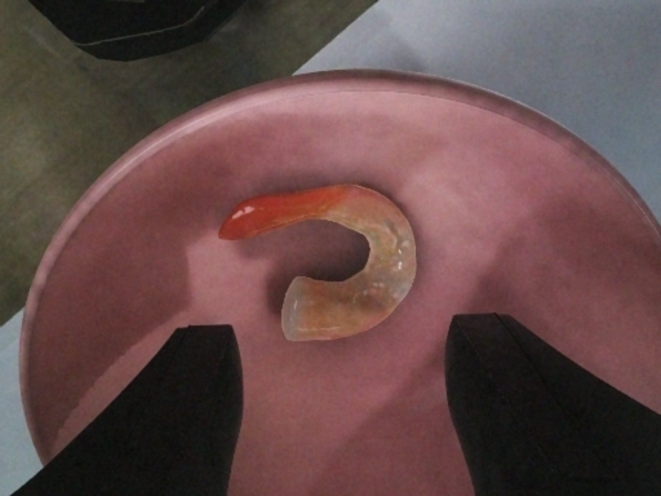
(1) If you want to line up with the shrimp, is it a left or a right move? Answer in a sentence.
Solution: For the shrimp, it's right.
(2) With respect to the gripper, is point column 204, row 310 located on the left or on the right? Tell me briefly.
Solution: Left, that's it.
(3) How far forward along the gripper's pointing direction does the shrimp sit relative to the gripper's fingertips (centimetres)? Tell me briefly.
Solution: Looks like 2.2 cm.
